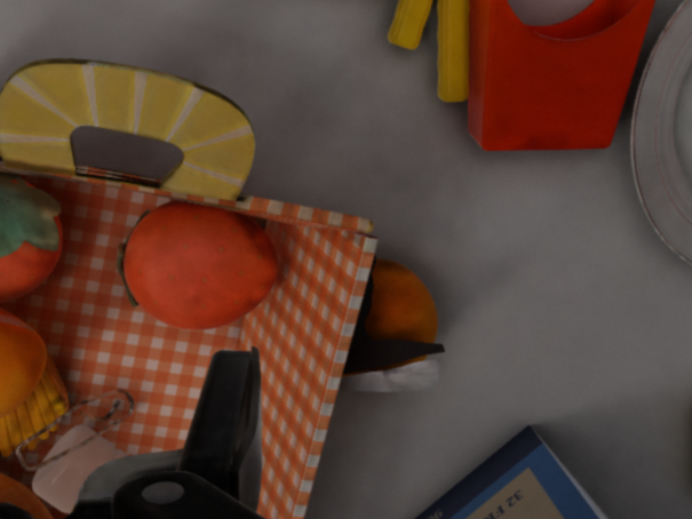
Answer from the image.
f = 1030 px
1. the spot at (209, 393) further from lens than the red toy fruit seen at (238, 270)
Return a boolean.
False
2. the depth at the spot at (360, 268)? Reply in plain English.
About 36.3 centimeters from the camera.
3. i need the depth for the spot at (550, 466)
Reply in plain English.
Roughly 48.0 centimeters from the viewpoint.
